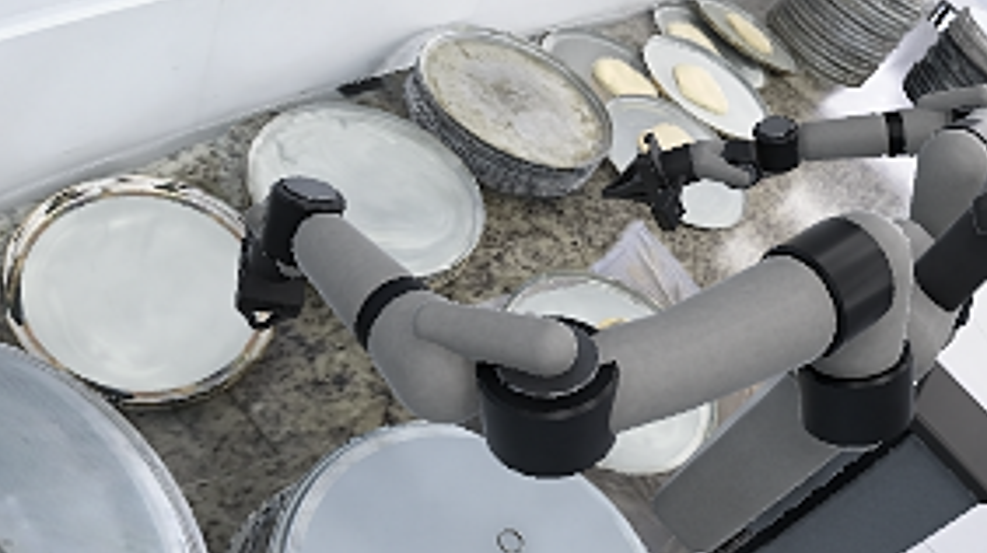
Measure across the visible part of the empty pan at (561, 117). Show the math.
Real span: about 36.9 cm
Edge pixels: (420, 49), (612, 145)
Span in the image = sqrt((612 - 420)^2 + (145 - 49)^2) = 215 px
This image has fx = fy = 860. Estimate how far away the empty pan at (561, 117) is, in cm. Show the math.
Distance = focal length * real span / span in the image = 860 * 36.9 / 215 = 147.6 cm
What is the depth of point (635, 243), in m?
1.445
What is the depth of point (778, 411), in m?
0.793
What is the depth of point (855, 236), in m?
0.578
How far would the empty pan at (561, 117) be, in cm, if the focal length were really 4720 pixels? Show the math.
Distance = focal length * real span / span in the image = 4720 * 36.9 / 215 = 810.1 cm
